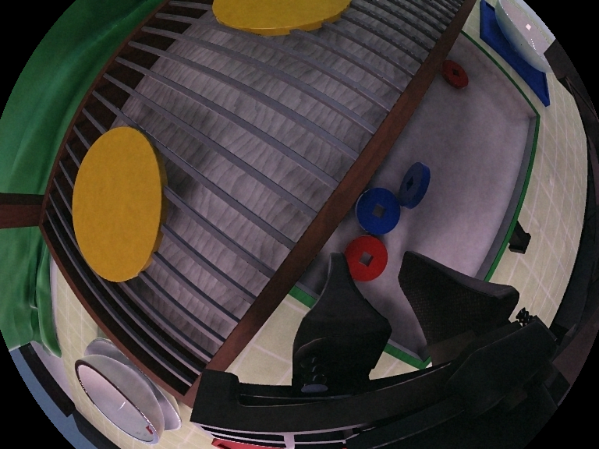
**Question:** What depth does the camera see the white bowl seen at (124, 387) at?
**Answer:** 10.2 cm

**Question:** Please report the distance between the lens and the blue coin seen at (370, 226).
**Answer:** 13.2 cm

**Question:** Is the red coin seen at (373, 245) nearer than 9 cm to the camera or not? Answer yes or no.
**Answer:** No

**Question:** Judge whether the surface at (246, 137) lies more than 20 cm away from the camera. Answer yes or no.
**Answer:** No

